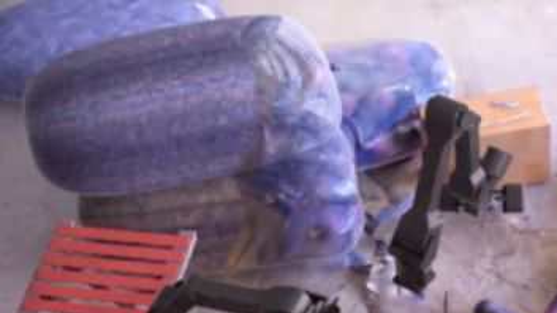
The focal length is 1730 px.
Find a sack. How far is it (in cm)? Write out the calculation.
Location: (84, 108)
Edge pixels: (25, 135), (331, 74)
Size in the image = √((331 - 25)² + (135 - 74)²) = 312 px
Real size ≈ 62.7 cm
Distance from the camera = focal length × real size / size in the image = 1730 × 62.7 / 312 = 347.7 cm
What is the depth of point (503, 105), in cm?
375.5
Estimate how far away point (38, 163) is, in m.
3.48
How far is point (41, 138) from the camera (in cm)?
343.3
